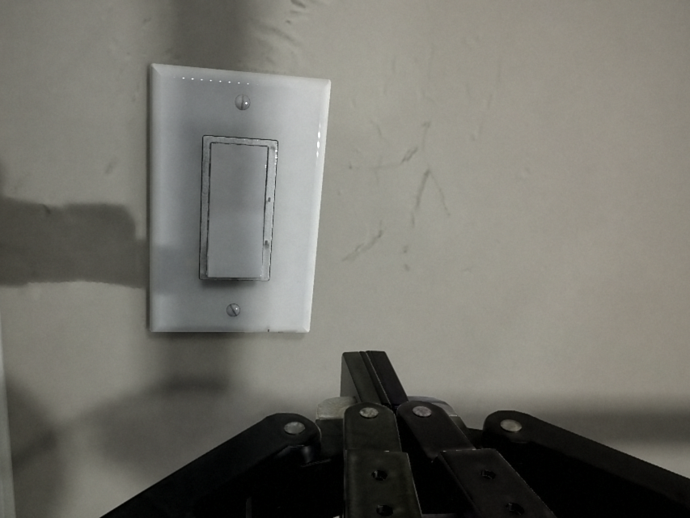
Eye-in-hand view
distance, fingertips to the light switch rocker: 4.4 inches
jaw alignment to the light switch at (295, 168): 0.7 inches left; 2.6 inches up
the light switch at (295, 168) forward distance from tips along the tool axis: 3.5 inches
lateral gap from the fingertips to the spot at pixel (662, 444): 8.8 inches right
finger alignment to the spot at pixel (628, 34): 5.9 inches right; 5.1 inches up
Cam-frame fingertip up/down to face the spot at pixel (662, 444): down
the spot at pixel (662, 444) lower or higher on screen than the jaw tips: lower
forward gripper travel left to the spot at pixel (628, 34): 4.4 inches
